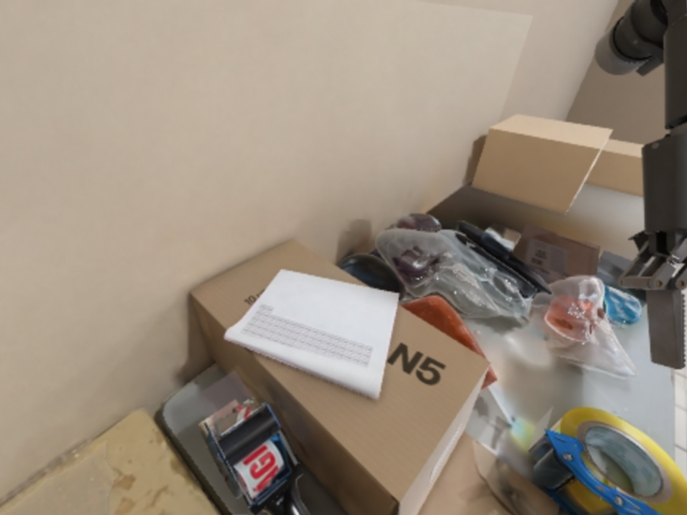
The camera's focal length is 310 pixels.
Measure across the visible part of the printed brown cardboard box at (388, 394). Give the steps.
Physical size ≈ 24.7 cm
Edge pixels: (306, 466), (453, 338)
Size in pixels = √((453 − 306)² + (466 − 338)²) = 195 px
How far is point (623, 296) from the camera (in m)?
0.671
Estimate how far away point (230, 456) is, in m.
0.294
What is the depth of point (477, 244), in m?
0.744
